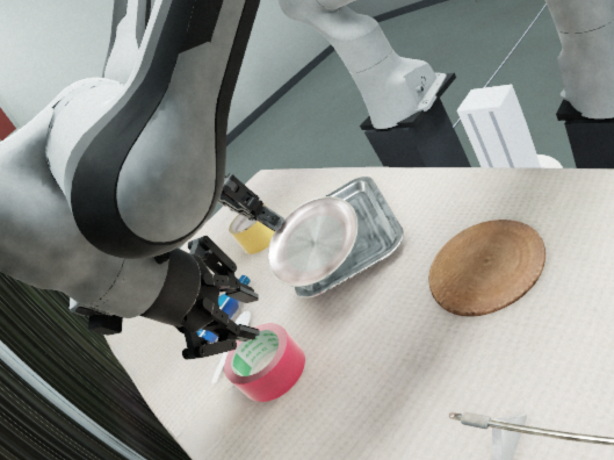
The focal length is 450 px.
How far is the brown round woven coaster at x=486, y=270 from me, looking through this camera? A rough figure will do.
0.53 m
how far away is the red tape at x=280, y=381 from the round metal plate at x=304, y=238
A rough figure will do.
0.20 m
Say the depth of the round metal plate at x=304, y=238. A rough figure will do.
0.64 m
